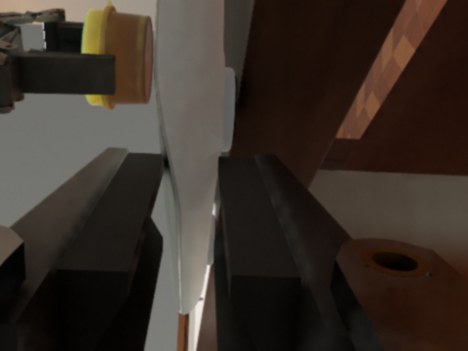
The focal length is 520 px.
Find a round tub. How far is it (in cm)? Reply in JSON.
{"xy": [136, 41], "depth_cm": 33.0}
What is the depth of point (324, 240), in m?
0.063
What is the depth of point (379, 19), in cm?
9.8
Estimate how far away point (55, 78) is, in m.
0.315
